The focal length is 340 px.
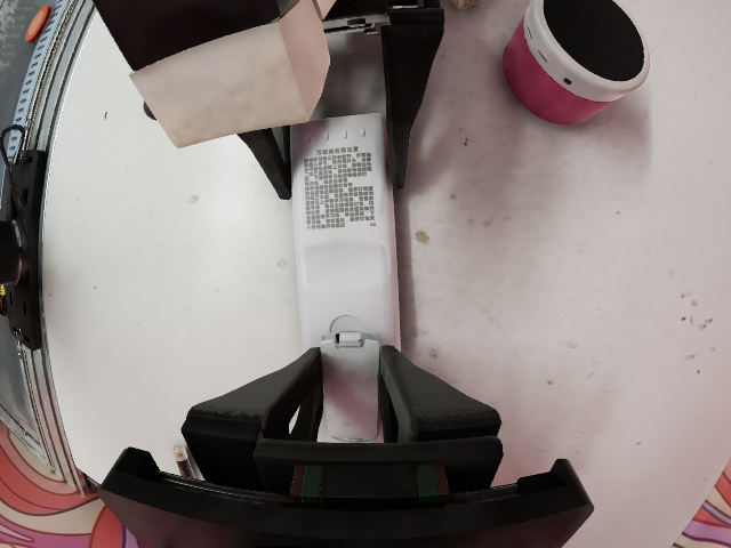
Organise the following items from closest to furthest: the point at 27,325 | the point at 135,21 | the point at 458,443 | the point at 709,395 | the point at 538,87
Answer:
1. the point at 135,21
2. the point at 458,443
3. the point at 538,87
4. the point at 709,395
5. the point at 27,325

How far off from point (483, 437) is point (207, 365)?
0.184 meters

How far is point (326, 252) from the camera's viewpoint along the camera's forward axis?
15.7cm

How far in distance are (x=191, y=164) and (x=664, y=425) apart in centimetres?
37.7

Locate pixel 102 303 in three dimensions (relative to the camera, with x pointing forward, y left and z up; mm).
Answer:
(201, 200, -22)

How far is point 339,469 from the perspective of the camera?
0.185 ft

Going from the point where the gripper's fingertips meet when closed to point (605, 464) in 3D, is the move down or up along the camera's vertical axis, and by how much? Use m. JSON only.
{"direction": "down", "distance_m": 0.099}

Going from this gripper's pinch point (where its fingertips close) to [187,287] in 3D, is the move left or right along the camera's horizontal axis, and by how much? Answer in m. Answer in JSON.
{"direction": "left", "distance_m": 0.104}

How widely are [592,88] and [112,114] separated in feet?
0.975

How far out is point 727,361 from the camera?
0.494ft

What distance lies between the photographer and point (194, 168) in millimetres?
179

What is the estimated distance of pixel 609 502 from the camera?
0.175 meters

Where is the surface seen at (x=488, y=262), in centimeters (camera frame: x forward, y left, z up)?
(16.7, -6.4, 0.6)

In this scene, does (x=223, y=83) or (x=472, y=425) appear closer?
(x=223, y=83)

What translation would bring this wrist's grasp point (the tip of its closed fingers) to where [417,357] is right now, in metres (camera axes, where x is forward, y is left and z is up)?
(0.031, -0.035, -0.007)

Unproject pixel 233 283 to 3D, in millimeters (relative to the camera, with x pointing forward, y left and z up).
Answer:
(185, 76, -6)

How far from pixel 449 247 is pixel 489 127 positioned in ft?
0.224

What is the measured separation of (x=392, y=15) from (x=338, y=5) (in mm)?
18

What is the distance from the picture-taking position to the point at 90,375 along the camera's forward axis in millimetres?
213

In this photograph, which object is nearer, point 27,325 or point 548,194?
point 548,194

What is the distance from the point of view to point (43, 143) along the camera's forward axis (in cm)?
19.9

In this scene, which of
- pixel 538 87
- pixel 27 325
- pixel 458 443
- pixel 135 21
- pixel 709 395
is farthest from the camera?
pixel 27 325

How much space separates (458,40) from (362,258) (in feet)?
0.444

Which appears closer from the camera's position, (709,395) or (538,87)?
(538,87)

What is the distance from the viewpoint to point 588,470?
6.86 inches

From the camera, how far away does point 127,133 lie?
182mm

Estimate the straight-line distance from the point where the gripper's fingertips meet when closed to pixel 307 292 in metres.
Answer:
0.038
